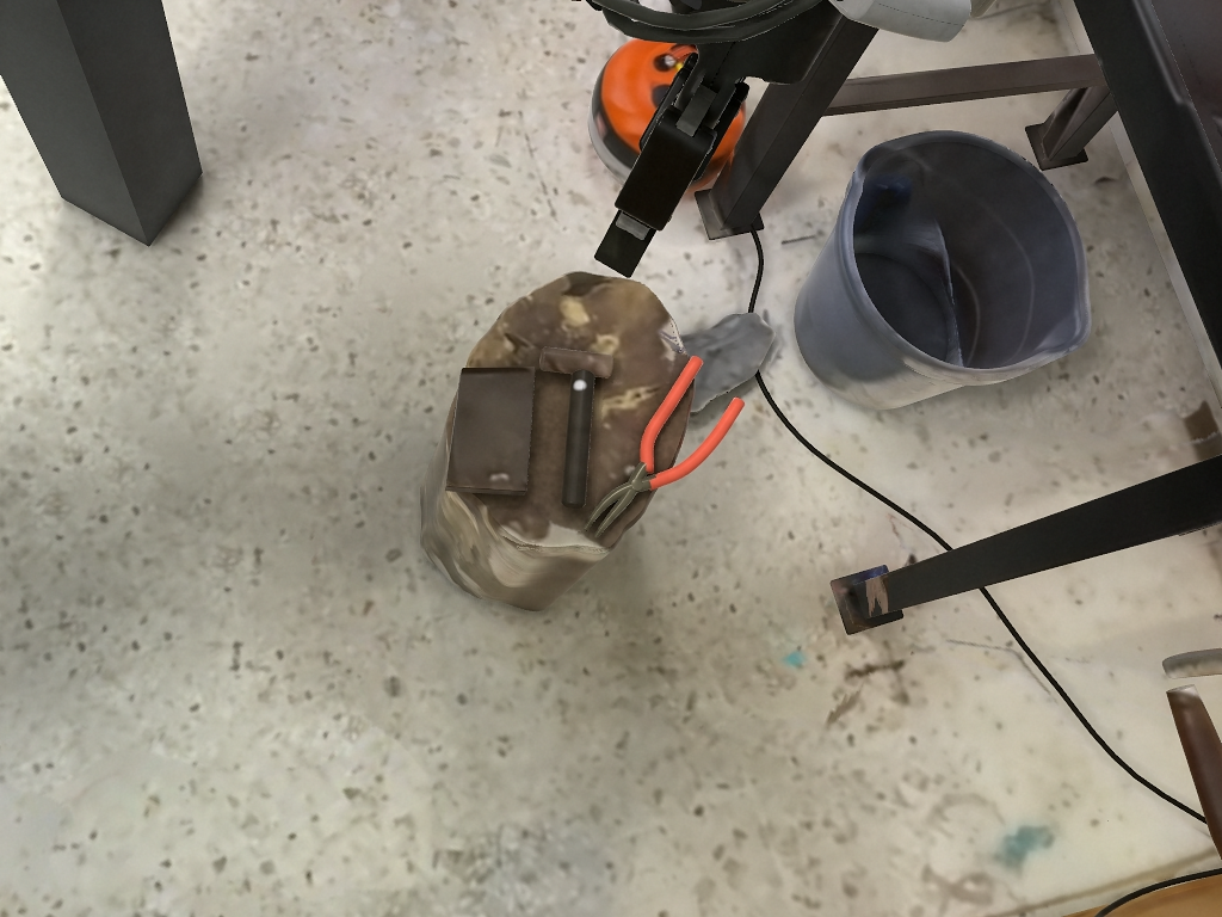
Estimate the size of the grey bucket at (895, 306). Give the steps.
True span ~ 33.4 cm
Opposite edges: (797, 297), (1078, 227)
Span in the image = sqrt((1078 - 797)**2 + (297 - 227)**2) = 290 px
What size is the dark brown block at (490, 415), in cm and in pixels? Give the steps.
True span ~ 10.9 cm
Opposite edges: (485, 492), (494, 367)
Span in the image = sqrt((494 - 485)**2 + (492 - 367)**2) = 125 px
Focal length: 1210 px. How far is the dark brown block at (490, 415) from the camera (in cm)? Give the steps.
Depth = focal length * true span / span in the image = 1210 * 10.9 / 125 = 105.5 cm
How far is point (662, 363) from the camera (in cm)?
108.6
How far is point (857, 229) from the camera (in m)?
1.535
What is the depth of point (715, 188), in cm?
154.6
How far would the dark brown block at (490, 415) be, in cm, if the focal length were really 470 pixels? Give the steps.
Depth = focal length * true span / span in the image = 470 * 10.9 / 125 = 41.0 cm
